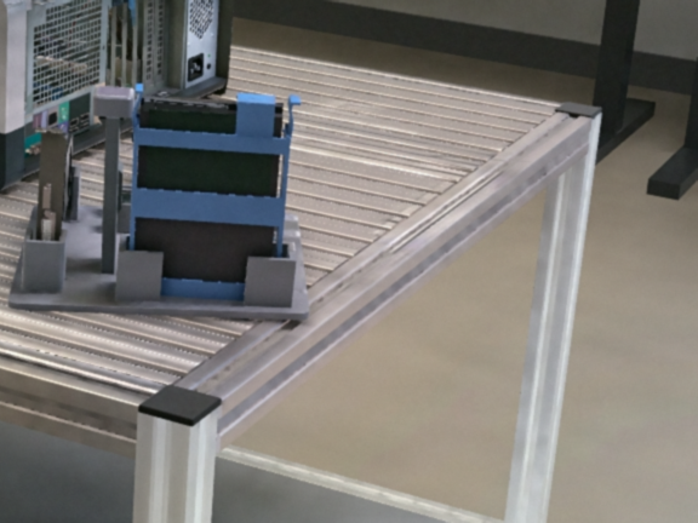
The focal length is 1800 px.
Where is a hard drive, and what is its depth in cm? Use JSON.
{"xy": [207, 222], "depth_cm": 129.6}
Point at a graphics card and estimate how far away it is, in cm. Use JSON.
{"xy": [50, 153], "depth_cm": 129.9}
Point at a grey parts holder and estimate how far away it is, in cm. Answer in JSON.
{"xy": [90, 251], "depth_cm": 139.9}
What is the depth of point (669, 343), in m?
3.060
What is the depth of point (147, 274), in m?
1.301
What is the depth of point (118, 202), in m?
1.343
